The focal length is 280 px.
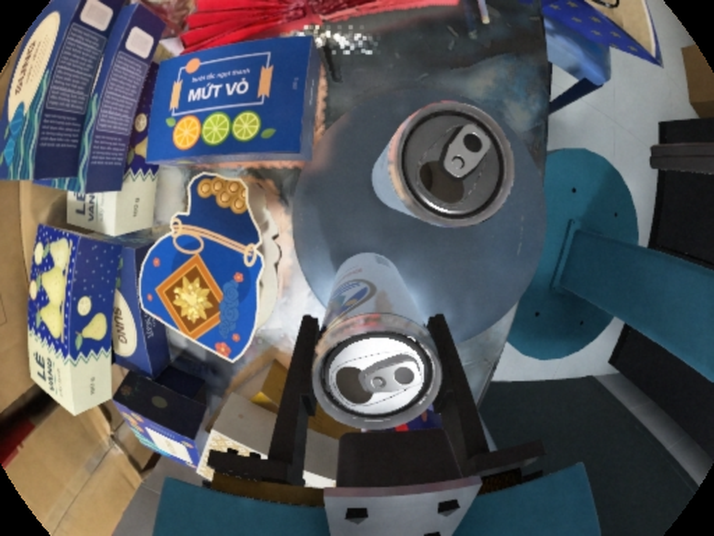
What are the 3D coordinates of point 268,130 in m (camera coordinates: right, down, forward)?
(-0.062, -0.096, 0.173)

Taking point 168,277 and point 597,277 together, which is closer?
point 168,277

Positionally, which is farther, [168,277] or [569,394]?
[569,394]

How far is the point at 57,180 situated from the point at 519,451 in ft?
1.07

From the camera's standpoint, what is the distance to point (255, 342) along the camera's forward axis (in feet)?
0.89

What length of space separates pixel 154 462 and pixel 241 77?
57.0cm

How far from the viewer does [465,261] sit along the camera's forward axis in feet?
0.81

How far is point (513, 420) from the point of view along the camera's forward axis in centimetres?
73.5

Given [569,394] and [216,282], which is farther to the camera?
[569,394]

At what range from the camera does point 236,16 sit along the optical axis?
0.577 ft

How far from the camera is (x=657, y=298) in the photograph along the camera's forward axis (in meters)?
0.26

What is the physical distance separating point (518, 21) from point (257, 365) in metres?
0.47

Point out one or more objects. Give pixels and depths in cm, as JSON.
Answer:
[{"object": "silver can", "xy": [373, 370], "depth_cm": 10.2}, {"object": "blue teapot-shaped box", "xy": [219, 240], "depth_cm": 19.5}]

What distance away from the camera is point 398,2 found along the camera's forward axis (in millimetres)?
180

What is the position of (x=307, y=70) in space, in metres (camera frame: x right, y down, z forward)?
(-0.035, -0.139, 0.162)

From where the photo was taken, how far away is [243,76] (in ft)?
0.53

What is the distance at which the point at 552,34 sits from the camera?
0.28 metres

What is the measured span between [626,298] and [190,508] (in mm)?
604
